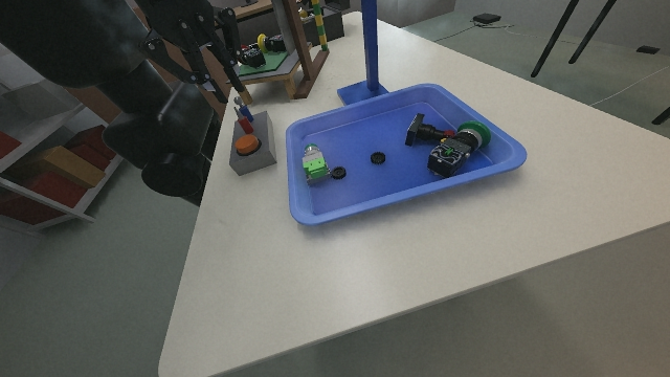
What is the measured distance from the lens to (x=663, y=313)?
62.6cm

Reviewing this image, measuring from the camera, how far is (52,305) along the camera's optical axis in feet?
3.618

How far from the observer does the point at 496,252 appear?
18.8 centimetres

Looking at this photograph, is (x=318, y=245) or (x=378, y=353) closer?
(x=318, y=245)

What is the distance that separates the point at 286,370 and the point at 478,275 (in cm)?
86.6

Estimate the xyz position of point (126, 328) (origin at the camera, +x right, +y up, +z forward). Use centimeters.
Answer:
(-100.8, -67.5, 93.9)

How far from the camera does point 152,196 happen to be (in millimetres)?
1550

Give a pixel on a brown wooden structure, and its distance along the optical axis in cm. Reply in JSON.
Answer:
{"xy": [294, 16], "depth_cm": 41.7}

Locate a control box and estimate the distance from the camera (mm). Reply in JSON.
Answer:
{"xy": [259, 147], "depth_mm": 325}

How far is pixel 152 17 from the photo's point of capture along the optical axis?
8.87 inches

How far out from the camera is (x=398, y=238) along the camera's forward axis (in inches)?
8.52

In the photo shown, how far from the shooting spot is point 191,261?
25.1 cm

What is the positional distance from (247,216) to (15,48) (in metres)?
0.492

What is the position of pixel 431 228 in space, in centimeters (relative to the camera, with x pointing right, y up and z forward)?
(10.7, -4.5, 21.5)

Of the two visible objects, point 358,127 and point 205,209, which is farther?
point 358,127

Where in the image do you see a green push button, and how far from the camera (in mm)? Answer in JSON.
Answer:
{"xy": [451, 150], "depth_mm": 234}

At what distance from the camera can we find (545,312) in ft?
2.235

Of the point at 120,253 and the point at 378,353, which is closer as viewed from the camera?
the point at 378,353

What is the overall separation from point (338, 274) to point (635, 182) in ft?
1.066

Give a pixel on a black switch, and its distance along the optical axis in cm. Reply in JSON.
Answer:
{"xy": [421, 131], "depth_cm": 28.4}

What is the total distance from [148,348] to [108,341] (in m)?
0.242
